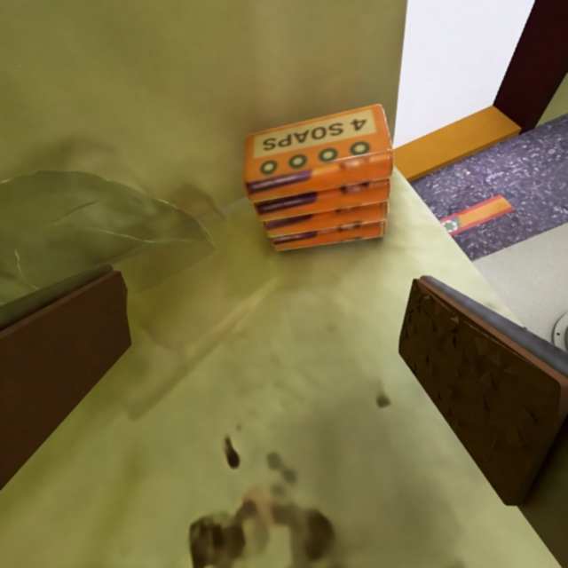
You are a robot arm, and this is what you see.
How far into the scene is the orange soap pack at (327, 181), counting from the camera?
13.2 centimeters
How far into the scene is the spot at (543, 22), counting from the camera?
103.6 centimeters
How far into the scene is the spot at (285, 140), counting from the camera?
14.1 centimeters
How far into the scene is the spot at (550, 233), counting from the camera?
72.3 centimeters
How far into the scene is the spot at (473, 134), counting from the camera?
133.2 centimeters
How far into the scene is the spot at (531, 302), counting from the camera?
66.9 centimeters
